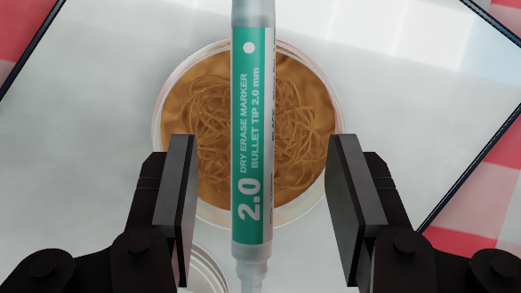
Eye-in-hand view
How far is the green marker in front of your fingers, counting only the direction they point?
Answer: 30 mm
How much further along its pointing direction must the tool tip go to reach the level of point (352, 122)?
A. 22 mm B. 105 mm C. 48 mm
Answer: B.
Is point (352, 122) left or right of the gripper, and by how much?
A. right: 53 mm B. left: 53 mm
Answer: A.
How far laterally do the gripper fingers have to travel to be aligned with point (285, 123)?
Answer: right: 14 mm
